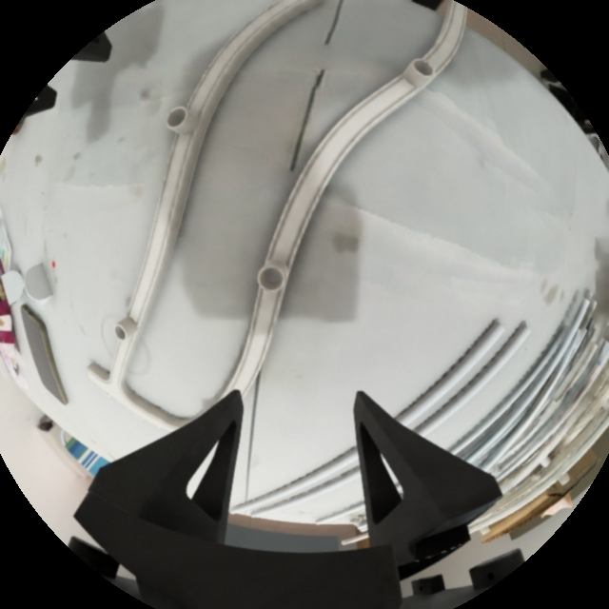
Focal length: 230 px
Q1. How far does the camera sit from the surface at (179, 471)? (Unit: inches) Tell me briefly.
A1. Approximately 1.7 in.

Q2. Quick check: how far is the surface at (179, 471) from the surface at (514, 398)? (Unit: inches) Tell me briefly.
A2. Best guess: 11.9 in.

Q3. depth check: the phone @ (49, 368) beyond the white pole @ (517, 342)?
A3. Yes

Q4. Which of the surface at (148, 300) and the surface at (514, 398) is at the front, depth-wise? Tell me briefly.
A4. It looks like the surface at (148, 300) is nearer.

